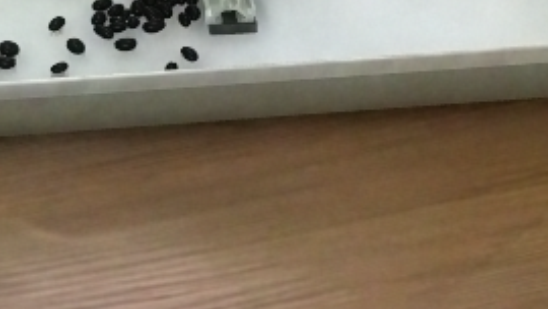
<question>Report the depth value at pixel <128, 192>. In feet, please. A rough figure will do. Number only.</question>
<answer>4</answer>
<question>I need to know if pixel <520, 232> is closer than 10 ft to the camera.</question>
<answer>yes</answer>
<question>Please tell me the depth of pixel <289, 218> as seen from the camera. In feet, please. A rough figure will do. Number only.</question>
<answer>4</answer>
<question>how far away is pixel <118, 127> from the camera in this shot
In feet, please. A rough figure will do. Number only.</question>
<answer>4</answer>
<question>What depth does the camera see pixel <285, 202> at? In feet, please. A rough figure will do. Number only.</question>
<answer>4</answer>
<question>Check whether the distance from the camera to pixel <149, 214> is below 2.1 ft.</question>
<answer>no</answer>
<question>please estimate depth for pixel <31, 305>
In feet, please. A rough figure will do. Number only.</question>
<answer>4</answer>
